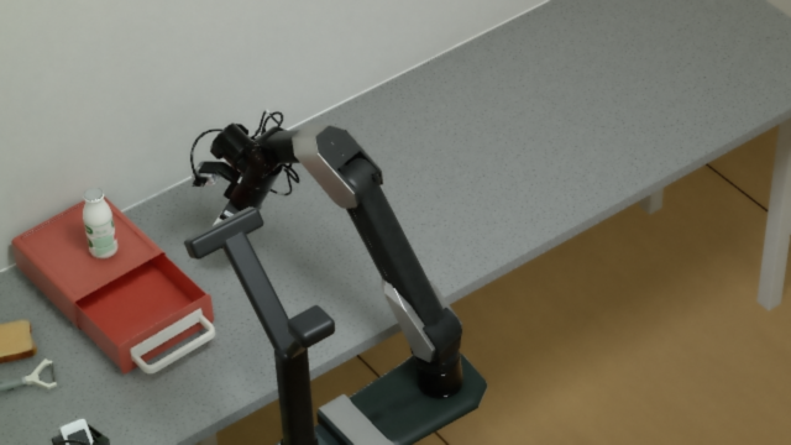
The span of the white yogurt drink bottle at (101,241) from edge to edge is 0.05 metres.
